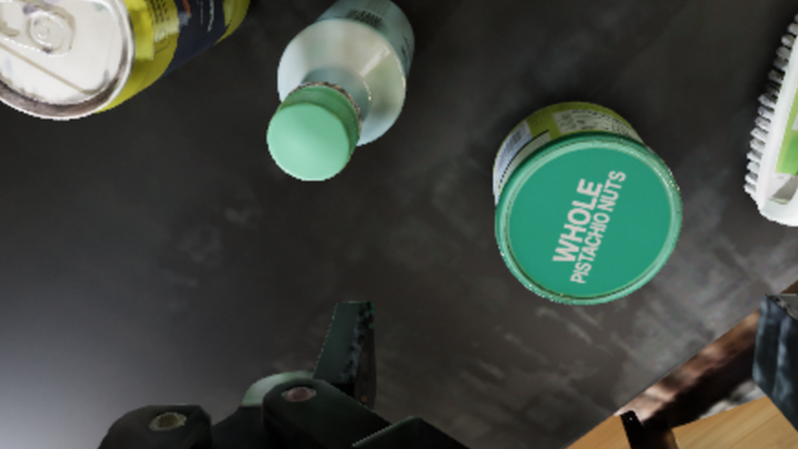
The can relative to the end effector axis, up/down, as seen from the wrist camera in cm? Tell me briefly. Roughly 7.1 cm up.
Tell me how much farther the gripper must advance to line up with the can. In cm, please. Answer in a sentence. The can is 7.8 cm ahead.
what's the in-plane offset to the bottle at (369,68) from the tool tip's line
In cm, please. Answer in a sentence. Go 5.1 cm left and 5.0 cm up.
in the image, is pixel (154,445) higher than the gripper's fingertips No.
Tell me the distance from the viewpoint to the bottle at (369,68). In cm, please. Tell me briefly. Somewhere near 25.7 cm.
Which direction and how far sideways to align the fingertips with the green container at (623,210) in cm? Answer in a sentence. It's 5.9 cm right.
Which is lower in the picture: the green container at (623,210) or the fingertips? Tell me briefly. In the picture, the fingertips appear lower than the green container at (623,210).
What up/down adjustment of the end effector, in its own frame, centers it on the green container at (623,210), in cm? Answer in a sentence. It's 1.9 cm down.
